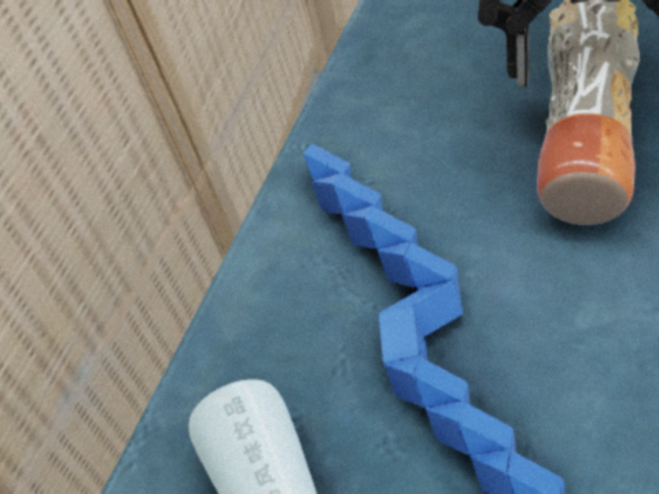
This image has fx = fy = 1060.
Looking at the pale bottle at 257,441 and the plastic drink bottle at 588,117, the one further back is the plastic drink bottle.
Point 190,448 lies at roughly 26 inches from the camera.
Ranking the blue snake puzzle at 424,378 and point 267,24 by depth, the farther comes out as point 267,24.
The distance from the camera to point 313,30 is 71 inches.
Judging by eye, point 647,104 is 30 inches from the camera.
A string stretched from the plastic drink bottle at 588,117 to the pale bottle at 257,441 would measure 12 inches.
